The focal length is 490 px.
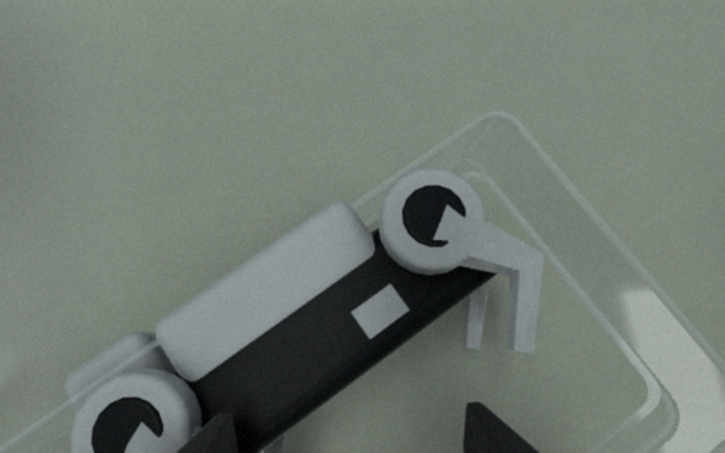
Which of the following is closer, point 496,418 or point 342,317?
point 496,418

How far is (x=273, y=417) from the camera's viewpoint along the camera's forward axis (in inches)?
4.47

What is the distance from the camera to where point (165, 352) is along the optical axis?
4.63 inches

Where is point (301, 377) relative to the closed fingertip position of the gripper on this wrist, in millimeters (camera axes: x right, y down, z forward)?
(-12, -8, 10)

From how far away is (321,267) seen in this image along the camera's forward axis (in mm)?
121

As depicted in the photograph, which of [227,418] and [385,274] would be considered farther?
[385,274]

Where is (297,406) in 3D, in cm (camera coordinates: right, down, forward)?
(-1.5, 4.2, 11.4)

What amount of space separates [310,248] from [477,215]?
0.041 metres

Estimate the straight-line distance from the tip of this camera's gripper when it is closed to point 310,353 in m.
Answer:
0.020

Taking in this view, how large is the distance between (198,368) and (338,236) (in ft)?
0.149

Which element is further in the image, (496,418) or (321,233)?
(321,233)

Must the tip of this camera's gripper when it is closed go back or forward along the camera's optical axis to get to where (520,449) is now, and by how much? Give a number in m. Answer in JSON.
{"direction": "back", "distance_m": 0.024}

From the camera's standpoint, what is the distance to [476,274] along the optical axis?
0.122m

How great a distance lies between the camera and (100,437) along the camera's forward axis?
10.1 cm

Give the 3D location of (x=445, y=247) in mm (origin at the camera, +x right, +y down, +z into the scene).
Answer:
(19, 5, 111)

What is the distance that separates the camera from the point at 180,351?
116mm

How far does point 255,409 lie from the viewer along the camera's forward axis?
0.114m

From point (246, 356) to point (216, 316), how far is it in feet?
0.039

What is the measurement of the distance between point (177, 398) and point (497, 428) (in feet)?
0.214

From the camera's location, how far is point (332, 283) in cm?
12.0

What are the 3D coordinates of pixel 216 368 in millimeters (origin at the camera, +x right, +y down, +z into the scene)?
(-34, 33, 116)

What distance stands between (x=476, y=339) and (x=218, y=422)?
8.9 cm

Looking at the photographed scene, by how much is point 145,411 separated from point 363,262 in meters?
0.057

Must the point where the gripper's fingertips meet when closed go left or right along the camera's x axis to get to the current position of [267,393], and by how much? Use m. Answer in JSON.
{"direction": "left", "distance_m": 0.020}

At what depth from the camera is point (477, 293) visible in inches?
6.25
